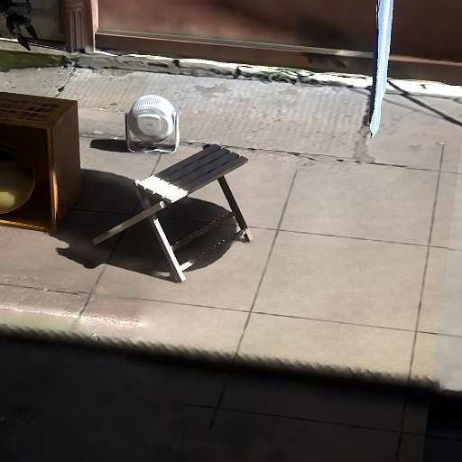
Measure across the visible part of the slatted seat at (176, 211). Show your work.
True span ≈ 31.6 cm
Edges: (154, 174), (204, 257)
Span in pixels = √((204 − 154)² + (257 − 174)²) = 97 px
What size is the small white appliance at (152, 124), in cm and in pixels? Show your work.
True span ≈ 21.8 cm
Edges: (152, 94), (152, 153)
Span in pixels = 153 − 94 = 59 px
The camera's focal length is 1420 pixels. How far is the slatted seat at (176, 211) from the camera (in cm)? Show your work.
Distance = focal length × true span ÷ span in pixels = 1420 × 31.6 ÷ 97 = 462.6 cm
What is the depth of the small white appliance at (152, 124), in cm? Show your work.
Distance = focal length × true span ÷ span in pixels = 1420 × 21.8 ÷ 59 = 524.7 cm
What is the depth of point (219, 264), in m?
4.53
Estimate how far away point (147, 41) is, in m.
5.78
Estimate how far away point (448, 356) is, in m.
4.10
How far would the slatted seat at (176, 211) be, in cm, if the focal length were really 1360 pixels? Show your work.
Distance = focal length × true span ÷ span in pixels = 1360 × 31.6 ÷ 97 = 443.1 cm
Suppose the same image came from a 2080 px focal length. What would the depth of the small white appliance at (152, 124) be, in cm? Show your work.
Distance = focal length × true span ÷ span in pixels = 2080 × 21.8 ÷ 59 = 768.5 cm
